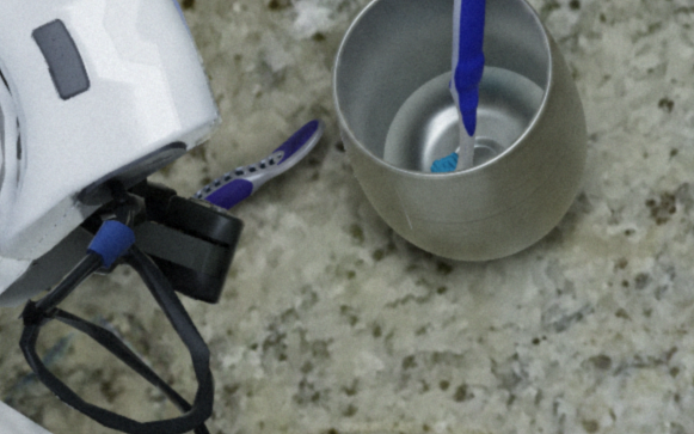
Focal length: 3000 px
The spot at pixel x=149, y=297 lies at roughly 1.160 metres from the camera.
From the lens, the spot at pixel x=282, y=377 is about 1.140 metres away.
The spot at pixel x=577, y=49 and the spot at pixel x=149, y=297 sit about 0.191 metres from each other.
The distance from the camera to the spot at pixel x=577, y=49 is 1.161 metres.
